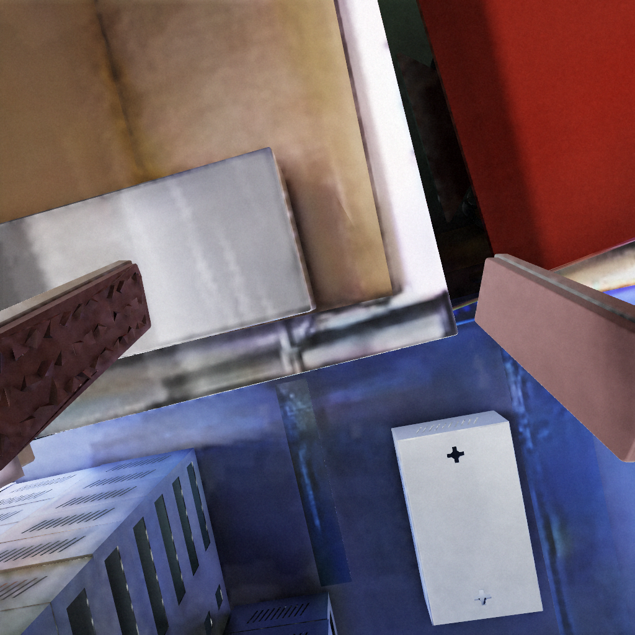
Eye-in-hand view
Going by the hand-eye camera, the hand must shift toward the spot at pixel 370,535 down.
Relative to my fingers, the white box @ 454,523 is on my right.
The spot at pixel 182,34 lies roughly nineteen centimetres from the fingertips.
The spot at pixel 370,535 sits thirty-two centimetres from the camera.
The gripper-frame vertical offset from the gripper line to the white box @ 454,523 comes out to twenty-four centimetres down.
